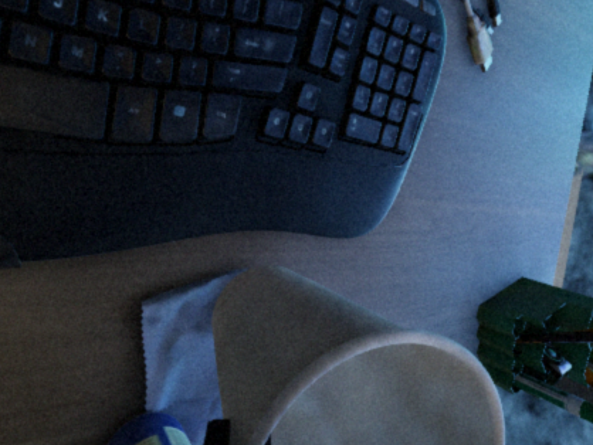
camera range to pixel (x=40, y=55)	14.9 cm.
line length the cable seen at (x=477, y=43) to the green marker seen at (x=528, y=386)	39.5 cm.
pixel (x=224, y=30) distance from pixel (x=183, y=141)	6.5 cm.
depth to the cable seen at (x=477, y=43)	39.4 cm.
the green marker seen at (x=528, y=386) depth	49.5 cm.
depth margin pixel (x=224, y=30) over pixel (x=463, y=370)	6.4 cm.
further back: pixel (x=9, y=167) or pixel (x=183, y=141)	Pixel (x=183, y=141).
